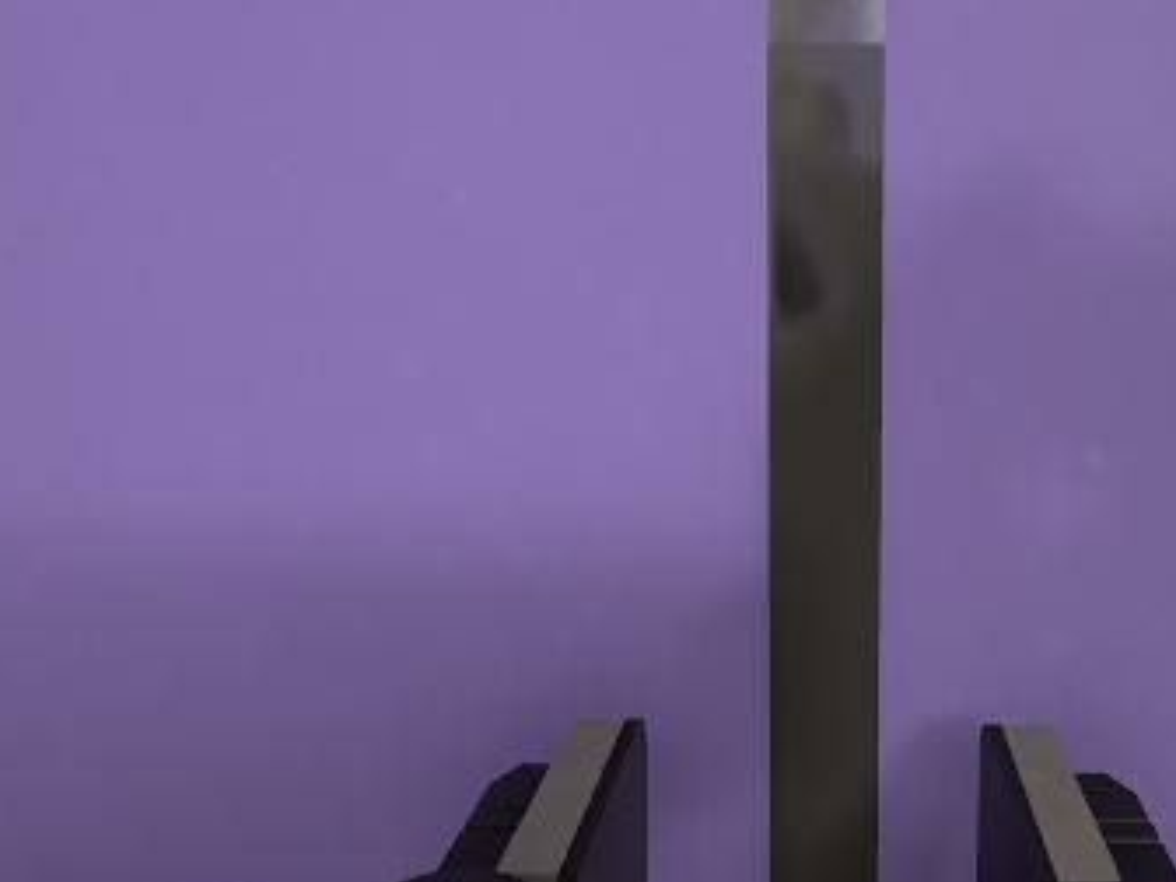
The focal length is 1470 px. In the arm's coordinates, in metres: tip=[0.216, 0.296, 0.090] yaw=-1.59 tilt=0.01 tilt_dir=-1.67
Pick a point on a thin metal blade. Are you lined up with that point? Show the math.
Thin metal blade: pixel (841, 22)
Spot straight below the gripper: (812, 758)
Gap right in the picture ≈ 0.001 m
Gap up in the picture ≈ 0.081 m
Picture right, in the arm's axes = (cos(yaw), sin(yaw)) = (cos(-1.59), sin(-1.59)) = (-0.019, -1.000)
Picture up, in the arm's axes = (-sin(yaw), cos(yaw)) = (1.000, -0.019)
Move = gap right × picture right + gap up × picture up = 0.001 × (-0.019, -1.000) + 0.081 × (1.000, -0.019) = (0.081, -0.003) m
Target = tip + move = (0.216, 0.296) + (0.081, -0.003) = (0.297, 0.293) m
Length of the move = √(0.081² + (-0.003)²) = 0.081 m
Lined up (within 0.02 m)? 0.081 ≥ 0.02, so no
